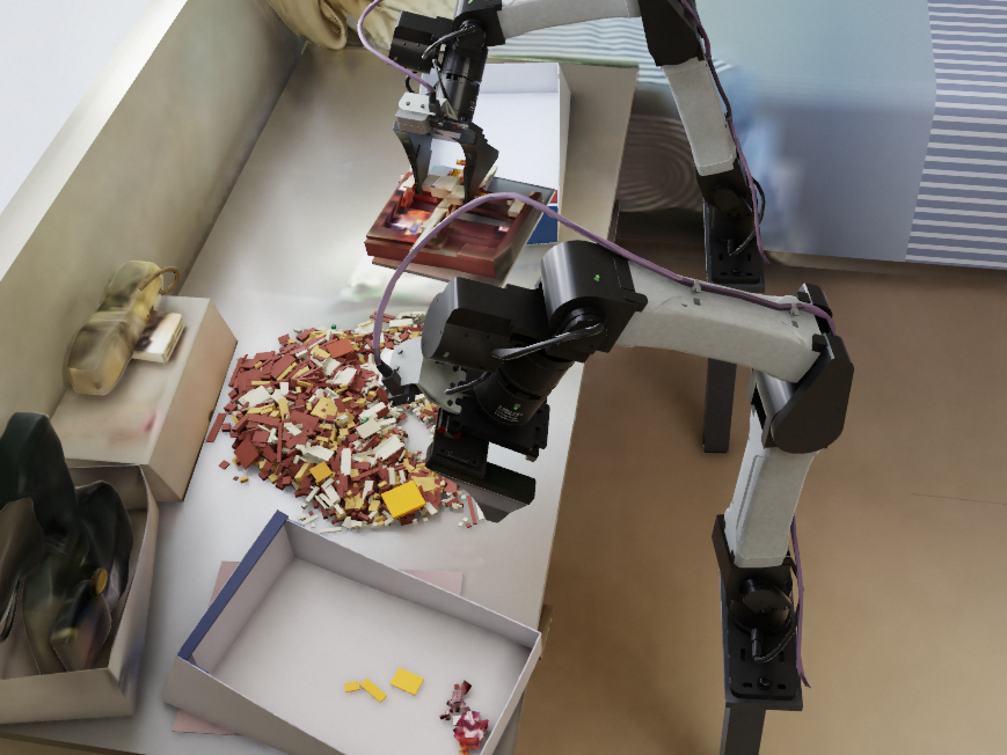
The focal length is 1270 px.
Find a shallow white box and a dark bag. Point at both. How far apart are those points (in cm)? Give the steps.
Shallow white box: at (294, 608), depth ≈ 145.2 cm
Dark bag: at (82, 511), depth ≈ 143.6 cm
Gap across the image ≈ 26.3 cm
Depth gap = 145.2 − 143.6 = 1.6 cm
Total distance = √(gap across the image² + depth gap²) = √(26.3² + 1.6²) = 26.3 cm
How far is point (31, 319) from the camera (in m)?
1.523
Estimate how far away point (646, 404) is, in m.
2.267
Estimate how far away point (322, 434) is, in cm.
160.9
